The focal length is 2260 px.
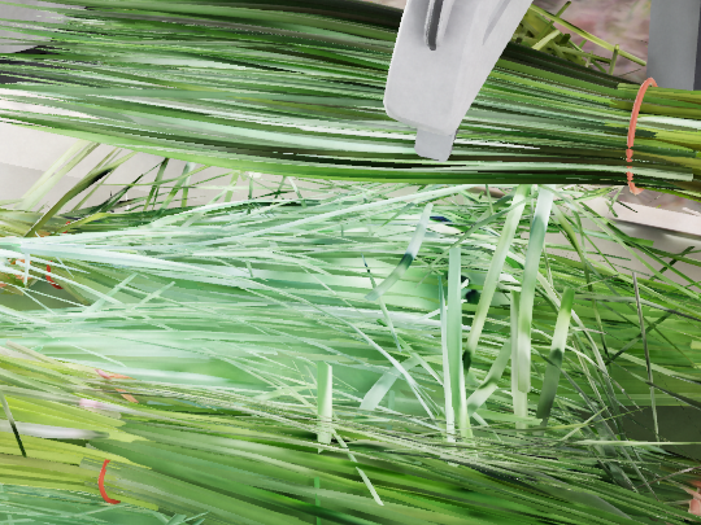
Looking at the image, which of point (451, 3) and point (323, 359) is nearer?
point (451, 3)

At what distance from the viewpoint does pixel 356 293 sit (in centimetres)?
124.4

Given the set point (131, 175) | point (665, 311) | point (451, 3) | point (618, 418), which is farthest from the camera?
point (131, 175)

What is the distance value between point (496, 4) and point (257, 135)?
6.28 inches

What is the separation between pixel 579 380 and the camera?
1.246 meters

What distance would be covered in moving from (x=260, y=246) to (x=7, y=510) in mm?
220

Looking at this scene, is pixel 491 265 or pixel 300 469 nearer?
pixel 300 469

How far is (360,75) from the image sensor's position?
1142 millimetres

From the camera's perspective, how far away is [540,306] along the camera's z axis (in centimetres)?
126.6

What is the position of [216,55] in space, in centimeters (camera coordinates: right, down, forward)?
(-6.9, -10.7, 116.4)

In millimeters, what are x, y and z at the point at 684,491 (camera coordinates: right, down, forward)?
(174, 120, 1180)

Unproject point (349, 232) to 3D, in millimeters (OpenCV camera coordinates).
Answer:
(0, -17, 1270)

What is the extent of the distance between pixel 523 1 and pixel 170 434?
0.277 m

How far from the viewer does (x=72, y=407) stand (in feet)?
3.732

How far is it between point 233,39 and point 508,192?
22.9 cm

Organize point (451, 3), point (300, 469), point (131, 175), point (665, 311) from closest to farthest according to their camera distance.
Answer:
1. point (451, 3)
2. point (300, 469)
3. point (665, 311)
4. point (131, 175)

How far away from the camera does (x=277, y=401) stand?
1158mm

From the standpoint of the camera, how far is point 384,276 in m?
1.243

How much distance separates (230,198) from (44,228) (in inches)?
4.54

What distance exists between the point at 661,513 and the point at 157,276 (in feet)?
1.104

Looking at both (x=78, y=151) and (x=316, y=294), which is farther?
(x=78, y=151)

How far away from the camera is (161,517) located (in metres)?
1.127

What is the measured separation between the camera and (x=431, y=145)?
111.7 cm
